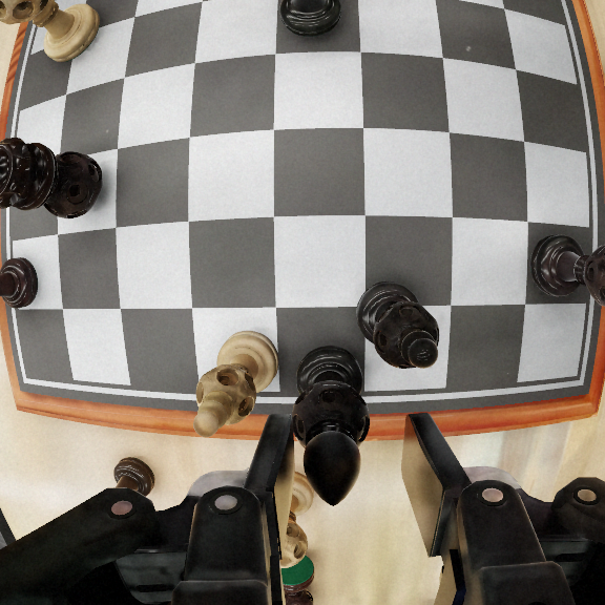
[request] In gripper coordinates, how is the spot at pixel x=604, y=151 offset from the fingertips? (in inches)
[reply] 5.6 inches right, 4.4 inches up and 2.6 inches forward
[request] Sideways distance, fingertips to the spot at pixel x=72, y=371? (in inches)
[reply] 5.8 inches left
[request] How far up or down in the gripper frame must the TCP shift to be aligned with the spot at pixel x=393, y=112? (in inches)
[reply] 4.6 inches up
[request] How far to go forward till I'm level with the spot at pixel x=72, y=371? (in inches)
[reply] 2.6 inches
[request] Along the viewing direction, how far away is the spot at pixel x=393, y=112? (in inches)
[reply] 5.8 inches
[request] Is the spot at pixel x=393, y=112 found on the right side of the jaws from the camera's view? Reply YES or NO.
[reply] YES
